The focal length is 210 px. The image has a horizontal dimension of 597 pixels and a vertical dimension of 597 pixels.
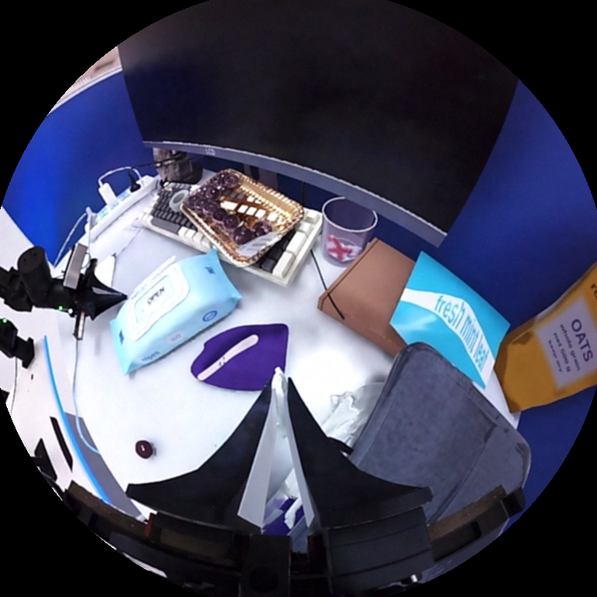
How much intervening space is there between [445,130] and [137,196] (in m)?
0.726

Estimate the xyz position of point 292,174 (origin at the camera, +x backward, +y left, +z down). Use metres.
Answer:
(-0.194, 0.006, -0.127)

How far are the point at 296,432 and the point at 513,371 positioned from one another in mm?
384

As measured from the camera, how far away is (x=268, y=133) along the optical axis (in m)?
0.168

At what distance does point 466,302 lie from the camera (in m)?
0.227

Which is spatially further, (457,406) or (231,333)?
(231,333)

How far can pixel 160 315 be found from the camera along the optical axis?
0.774 ft

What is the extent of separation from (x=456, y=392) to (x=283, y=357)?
0.187m

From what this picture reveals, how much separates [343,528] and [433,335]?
0.248 metres

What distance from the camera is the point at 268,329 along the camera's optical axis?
252 millimetres

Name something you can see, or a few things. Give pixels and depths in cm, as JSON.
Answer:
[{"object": "gold tray", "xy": [244, 231], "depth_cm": 27.8}, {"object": "sky blue wet wipes packet", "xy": [166, 305], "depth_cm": 23.8}, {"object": "white power strip", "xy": [134, 195], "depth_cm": 46.0}]

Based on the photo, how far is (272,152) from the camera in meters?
0.187

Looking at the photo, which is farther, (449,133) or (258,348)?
(258,348)

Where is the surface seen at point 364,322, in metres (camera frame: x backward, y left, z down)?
(-0.264, -0.085, 0.030)

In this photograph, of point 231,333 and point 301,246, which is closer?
point 231,333

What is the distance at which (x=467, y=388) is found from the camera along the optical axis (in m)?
0.146

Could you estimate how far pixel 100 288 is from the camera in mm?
261

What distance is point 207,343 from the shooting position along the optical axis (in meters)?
0.251
